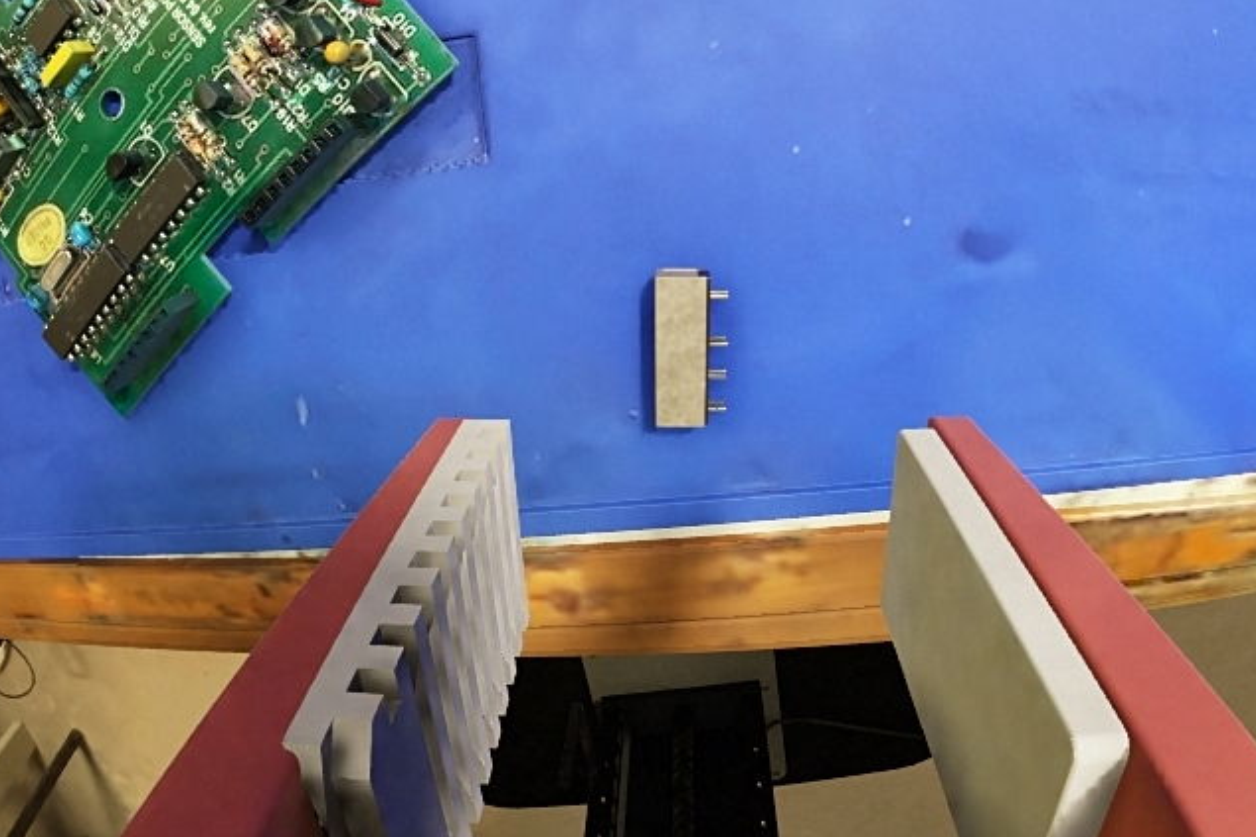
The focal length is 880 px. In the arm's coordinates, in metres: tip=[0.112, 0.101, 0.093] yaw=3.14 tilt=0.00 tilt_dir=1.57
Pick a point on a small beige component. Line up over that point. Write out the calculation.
Small beige component: at (679, 404)
Spot straight below the gripper: (696, 348)
Gap right in the picture ≈ -0.002 m
Gap up in the picture ≈ -0.008 m
Picture right, in the arm's axes = (cos(yaw), sin(yaw)) = (cos(3.14), sin(3.14)) = (-1.000, 0.002)
Picture up, in the arm's axes = (-sin(yaw), cos(yaw)) = (-0.002, -1.000)
Move = gap right × picture right + gap up × picture up = -0.002 × (-1.000, 0.002) + (-0.008) × (-0.002, -1.000) = (0.002, 0.008) m
New position = tip + move = (0.112, 0.101) + (0.002, 0.008) = (0.114, 0.109) m
Length of the move = √(0.002² + 0.008²) = 0.008 m
Already lined up (within 0.02 m)? 0.008 < 0.02, so yes
